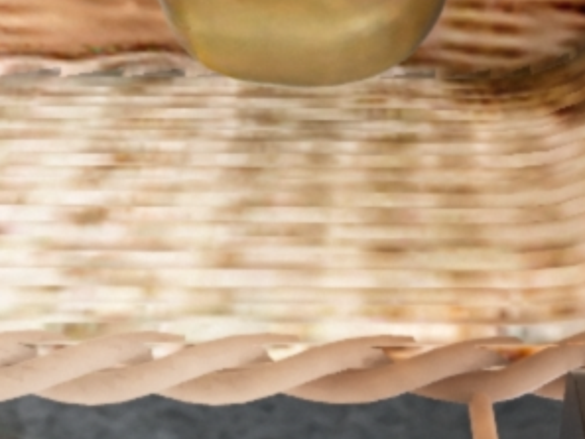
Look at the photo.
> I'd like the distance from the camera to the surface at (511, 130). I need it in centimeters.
Estimated at 24.5 cm.
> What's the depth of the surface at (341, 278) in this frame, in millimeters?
About 201 mm.
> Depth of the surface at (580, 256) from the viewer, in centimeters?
Estimated at 20.1 cm.
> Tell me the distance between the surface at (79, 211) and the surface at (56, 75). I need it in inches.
About 2.6 in apart.
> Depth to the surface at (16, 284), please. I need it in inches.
Somewhere near 8.0 in.
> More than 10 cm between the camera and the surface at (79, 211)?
Yes.
